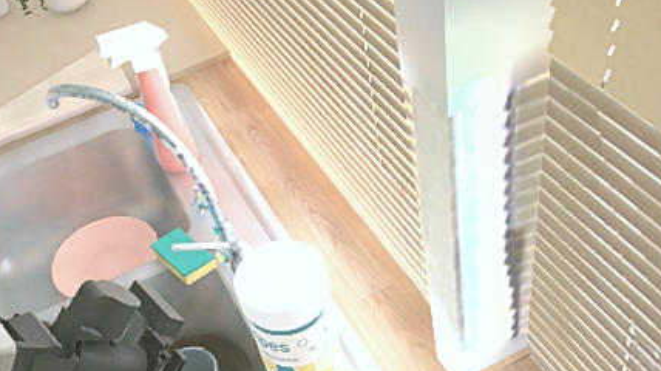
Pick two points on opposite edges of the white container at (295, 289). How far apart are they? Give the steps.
True size ~ 9.0 cm
Edge pixels: (256, 341), (332, 313)
Size in the image = sqrt((332 - 256)**2 + (341 - 313)**2) = 81 px
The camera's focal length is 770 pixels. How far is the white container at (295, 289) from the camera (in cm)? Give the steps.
Distance = focal length * true size / size in the image = 770 * 9.0 / 81 = 85.6 cm
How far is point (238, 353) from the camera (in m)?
1.207
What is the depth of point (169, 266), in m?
1.136
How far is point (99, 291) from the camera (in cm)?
87.0
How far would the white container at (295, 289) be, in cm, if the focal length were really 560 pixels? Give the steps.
Distance = focal length * true size / size in the image = 560 * 9.0 / 81 = 62.2 cm
